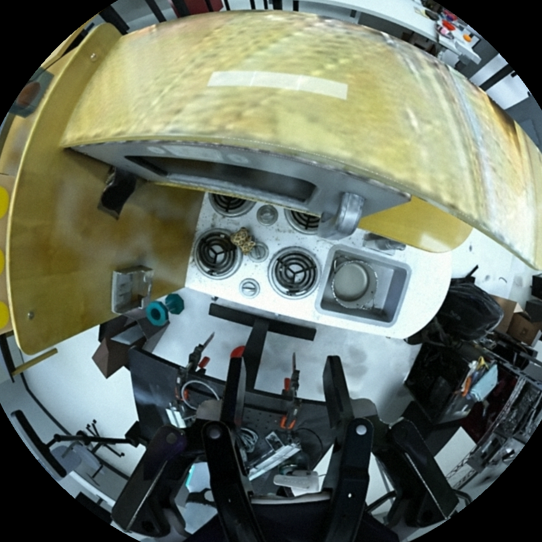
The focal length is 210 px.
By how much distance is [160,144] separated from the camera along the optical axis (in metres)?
0.119

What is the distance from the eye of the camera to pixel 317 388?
117.9cm

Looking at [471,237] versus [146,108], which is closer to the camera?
[146,108]

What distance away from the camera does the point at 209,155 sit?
133mm

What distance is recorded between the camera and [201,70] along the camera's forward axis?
94 mm

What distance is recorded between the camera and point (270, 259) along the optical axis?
0.528 metres

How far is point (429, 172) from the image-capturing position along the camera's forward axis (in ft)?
0.304

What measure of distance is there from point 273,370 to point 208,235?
3.179 feet

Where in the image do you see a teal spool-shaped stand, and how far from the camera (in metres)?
[159,314], 1.021 metres

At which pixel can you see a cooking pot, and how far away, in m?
[353, 292], 0.587 m

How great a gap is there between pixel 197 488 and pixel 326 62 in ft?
2.559

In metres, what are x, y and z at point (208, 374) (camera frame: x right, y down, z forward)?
(-0.405, 0.665, 1.220)

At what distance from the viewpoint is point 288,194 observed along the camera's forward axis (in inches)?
9.18

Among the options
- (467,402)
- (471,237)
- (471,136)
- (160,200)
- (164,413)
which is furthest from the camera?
(471,237)

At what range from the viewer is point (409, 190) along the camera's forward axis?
0.325 feet

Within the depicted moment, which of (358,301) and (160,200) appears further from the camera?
(358,301)

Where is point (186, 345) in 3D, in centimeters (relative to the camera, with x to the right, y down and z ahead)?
(-52.8, 46.7, 120.4)

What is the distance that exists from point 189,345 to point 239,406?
4.205 feet

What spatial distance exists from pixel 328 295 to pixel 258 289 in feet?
0.684
